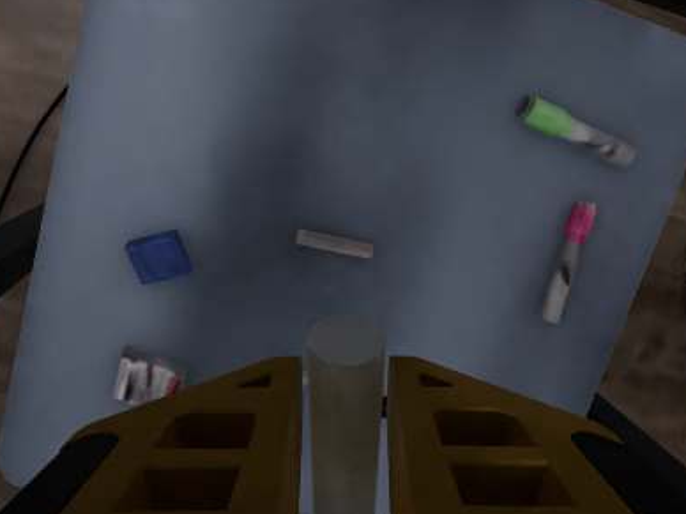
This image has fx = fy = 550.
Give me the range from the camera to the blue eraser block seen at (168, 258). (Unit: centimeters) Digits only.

35.6

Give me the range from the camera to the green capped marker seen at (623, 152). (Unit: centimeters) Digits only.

40.0

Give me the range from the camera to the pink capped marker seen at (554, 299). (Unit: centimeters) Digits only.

42.2

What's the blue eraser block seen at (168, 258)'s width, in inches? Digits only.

1.3

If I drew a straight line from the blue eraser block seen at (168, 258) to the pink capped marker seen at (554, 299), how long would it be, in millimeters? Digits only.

287

